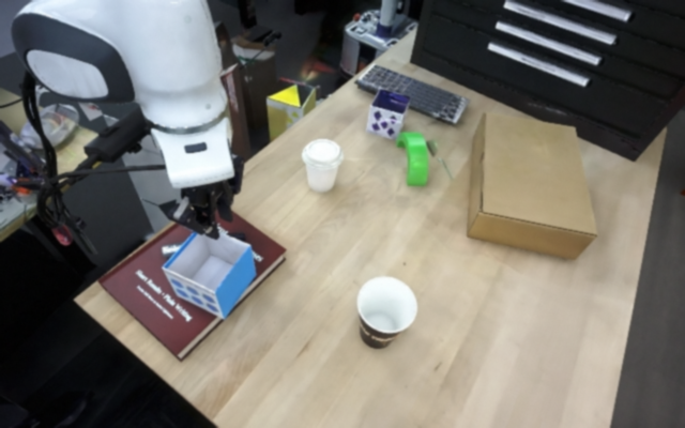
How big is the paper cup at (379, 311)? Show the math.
Physical span ≈ 11.0 cm
Endpoints: (359, 332), (406, 285)
Span in the image = √((406 - 359)² + (332 - 285)²) = 66 px
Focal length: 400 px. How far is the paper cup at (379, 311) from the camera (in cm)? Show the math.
Distance from the camera = focal length × physical span / span in the image = 400 × 11.0 / 66 = 66.7 cm
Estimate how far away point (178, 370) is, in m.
0.606
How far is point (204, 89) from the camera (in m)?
0.385
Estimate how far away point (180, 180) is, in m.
0.395
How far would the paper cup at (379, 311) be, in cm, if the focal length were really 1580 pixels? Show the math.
Distance from the camera = focal length × physical span / span in the image = 1580 × 11.0 / 66 = 263.3 cm
